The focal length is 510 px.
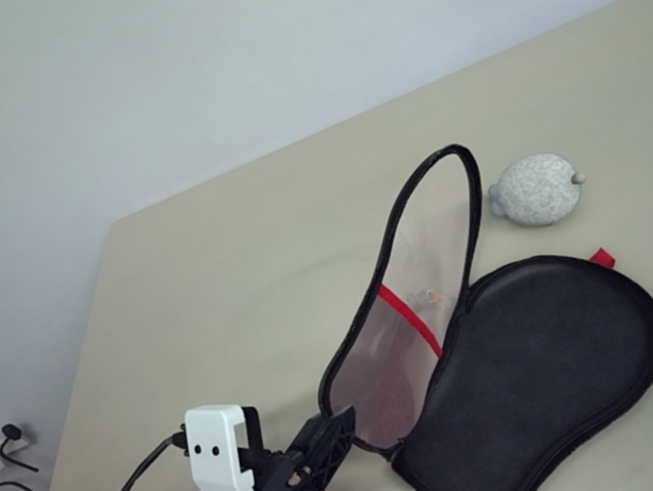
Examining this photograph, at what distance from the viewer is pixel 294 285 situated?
661mm

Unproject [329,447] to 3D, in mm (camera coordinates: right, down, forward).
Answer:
(2, 140, 361)

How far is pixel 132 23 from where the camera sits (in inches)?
31.12

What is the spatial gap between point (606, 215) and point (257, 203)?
0.499 metres

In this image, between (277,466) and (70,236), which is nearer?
(277,466)

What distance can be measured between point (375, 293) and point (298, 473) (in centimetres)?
14.5

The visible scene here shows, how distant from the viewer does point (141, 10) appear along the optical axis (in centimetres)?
78.4

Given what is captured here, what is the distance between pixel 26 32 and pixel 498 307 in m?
0.772

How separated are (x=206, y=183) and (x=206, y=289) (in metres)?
0.300

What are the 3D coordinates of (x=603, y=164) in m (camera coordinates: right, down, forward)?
(0.336, -0.099, 0.637)

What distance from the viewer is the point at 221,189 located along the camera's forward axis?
0.913 m

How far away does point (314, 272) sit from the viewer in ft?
2.188

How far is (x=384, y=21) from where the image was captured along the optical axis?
0.887 meters

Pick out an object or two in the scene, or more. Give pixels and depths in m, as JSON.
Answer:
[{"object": "black table tennis paddle case", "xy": [484, 387], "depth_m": 0.472}]

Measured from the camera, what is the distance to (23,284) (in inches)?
39.41

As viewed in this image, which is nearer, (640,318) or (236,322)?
(640,318)

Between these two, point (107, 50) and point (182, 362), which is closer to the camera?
point (182, 362)

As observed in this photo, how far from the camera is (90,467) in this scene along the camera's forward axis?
554mm
